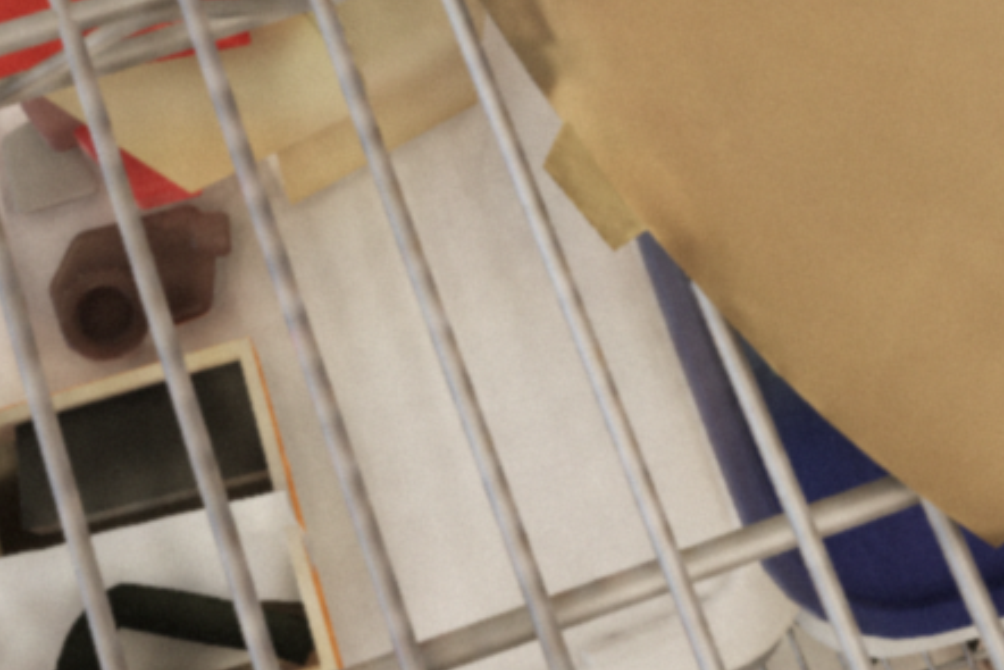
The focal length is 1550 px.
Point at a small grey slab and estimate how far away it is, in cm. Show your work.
Location: (37, 185)
Endpoints: (7, 173), (83, 153)
Size in the image = sqrt((83 - 7)^2 + (173 - 153)^2) = 79 px
Real size ≈ 3.4 cm
Distance = focal length * real size / size in the image = 1550 * 3.4 / 79 = 66.7 cm
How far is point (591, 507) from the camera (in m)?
0.637
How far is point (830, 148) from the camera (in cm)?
21.0
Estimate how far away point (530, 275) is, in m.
0.667
